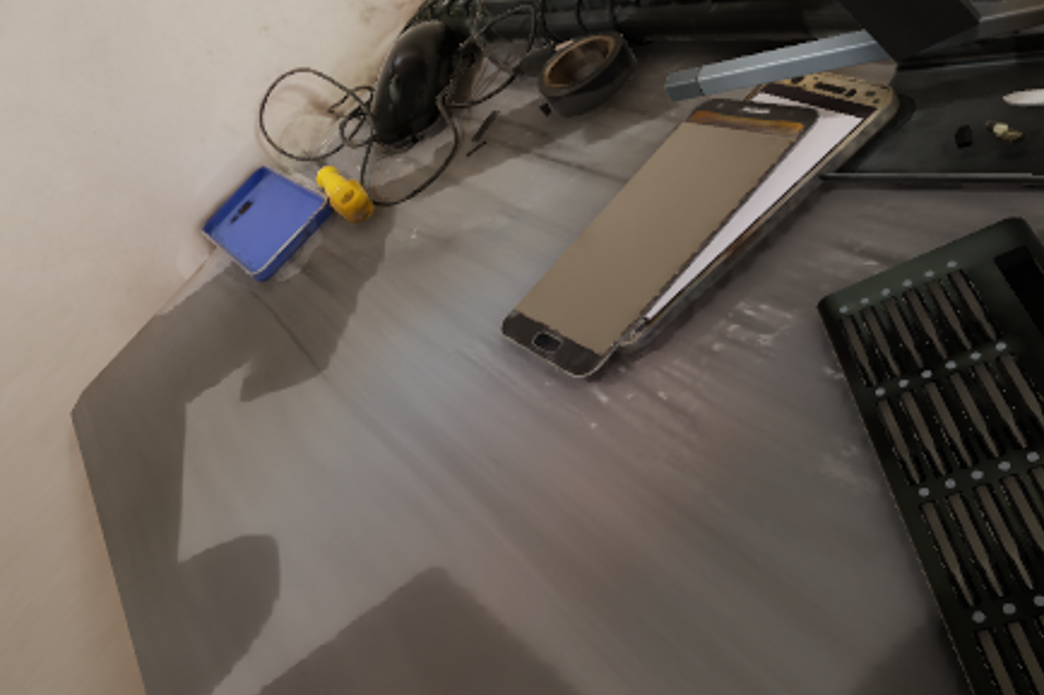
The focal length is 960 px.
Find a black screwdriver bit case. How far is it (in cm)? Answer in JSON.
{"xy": [982, 349], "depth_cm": 26.0}
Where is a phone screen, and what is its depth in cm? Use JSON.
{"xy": [691, 193], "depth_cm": 38.4}
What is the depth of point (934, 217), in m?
0.315
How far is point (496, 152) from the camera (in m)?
0.532
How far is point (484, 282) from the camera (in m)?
0.455
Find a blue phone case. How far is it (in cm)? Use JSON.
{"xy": [263, 248], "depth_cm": 64.6}
